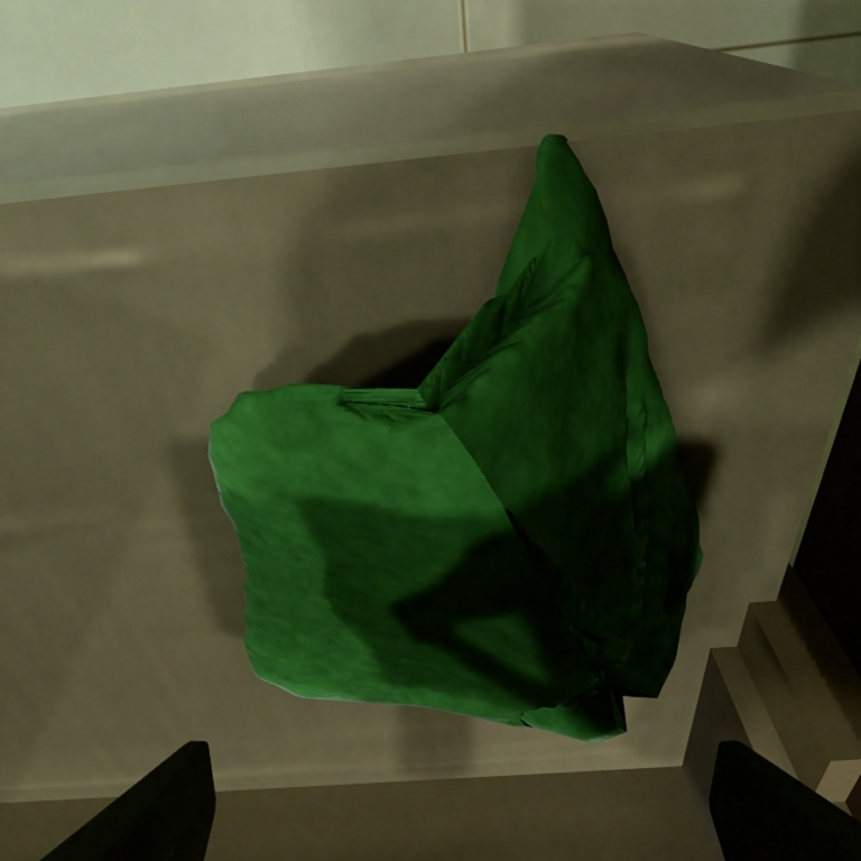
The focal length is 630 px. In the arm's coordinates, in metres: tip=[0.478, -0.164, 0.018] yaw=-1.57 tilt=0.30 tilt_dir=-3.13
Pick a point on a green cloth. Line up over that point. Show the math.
Green cloth: pixel (573, 420)
Where the gripper would land: (456, 611)
Offset right in the picture ≈ 0.021 m
Offset up in the picture ≈ 0.039 m
Picture right, in the arm's axes = (cos(yaw), sin(yaw)) = (cos(-1.57), sin(-1.57)) = (0.001, -1.000)
Picture up, in the arm's axes = (-sin(yaw), cos(yaw)) = (1.000, 0.001)
Move = offset right * picture right + offset up * picture up = 0.021 * (0.001, -1.000) + 0.039 * (1.000, 0.001) = (0.039, -0.021) m
New position = tip + move = (0.478, -0.164) + (0.039, -0.021) = (0.517, -0.185) m
Length of the move = sqrt(0.039^2 + (-0.021)^2) = 0.044 m
Lined up to begin with (within 0.02 m)? 0.044 >= 0.02, so no
